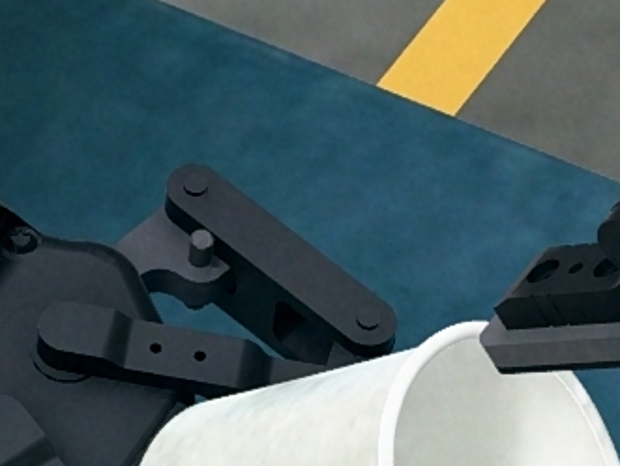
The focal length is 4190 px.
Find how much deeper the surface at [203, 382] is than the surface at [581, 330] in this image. Roughly 0.125 m.
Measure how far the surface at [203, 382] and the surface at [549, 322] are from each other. Roughly 0.134 m.
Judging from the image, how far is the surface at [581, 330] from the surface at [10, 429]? Roughly 0.155 m.
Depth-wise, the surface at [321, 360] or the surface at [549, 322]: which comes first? The surface at [549, 322].
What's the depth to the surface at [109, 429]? Roughly 0.839 m.
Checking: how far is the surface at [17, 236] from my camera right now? Roughly 0.865 m.
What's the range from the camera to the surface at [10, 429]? Roughly 0.827 m.
